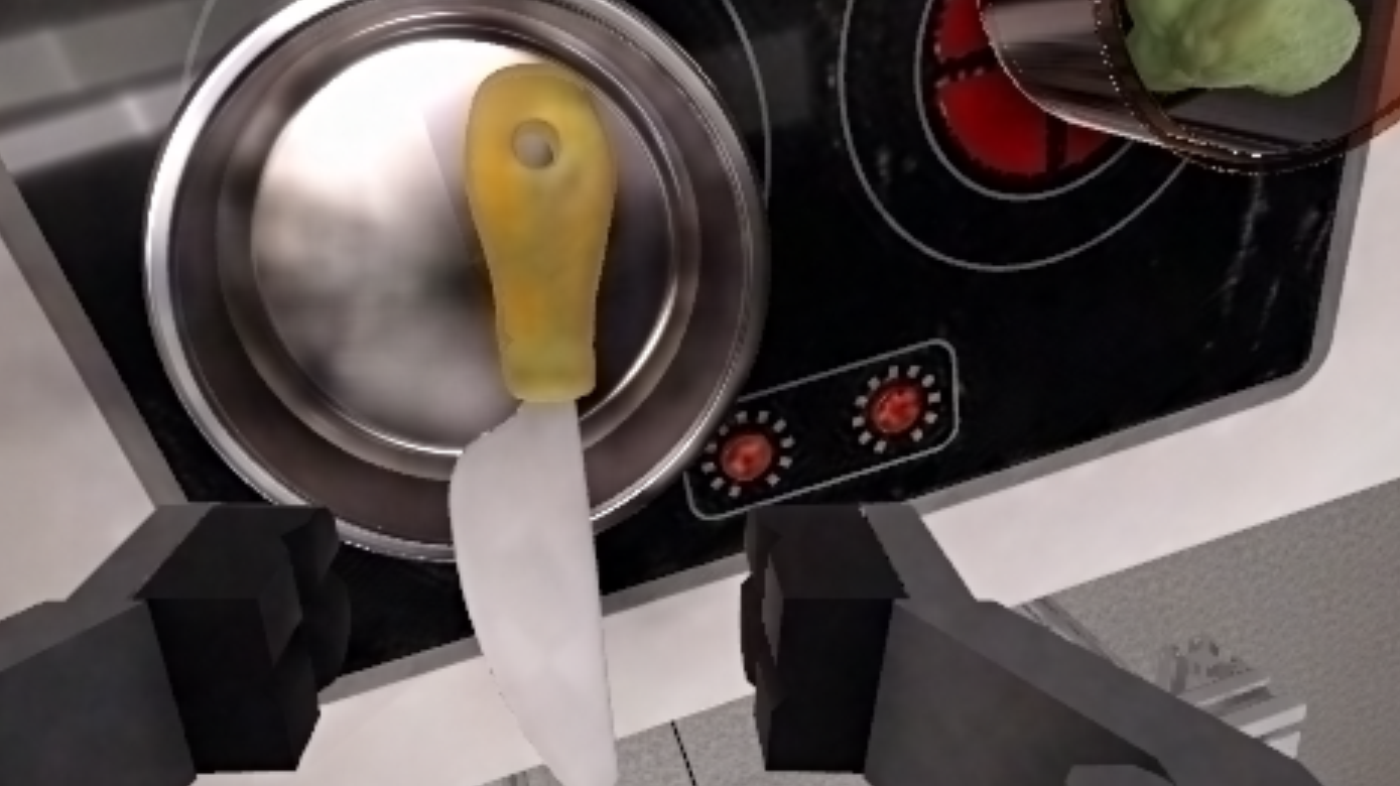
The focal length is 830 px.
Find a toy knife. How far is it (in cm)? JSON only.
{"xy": [494, 500], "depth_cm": 14.9}
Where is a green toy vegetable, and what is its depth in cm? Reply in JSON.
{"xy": [1192, 28], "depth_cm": 14.3}
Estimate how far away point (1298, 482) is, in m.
0.237
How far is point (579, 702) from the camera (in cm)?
15.7
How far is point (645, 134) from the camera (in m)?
0.154
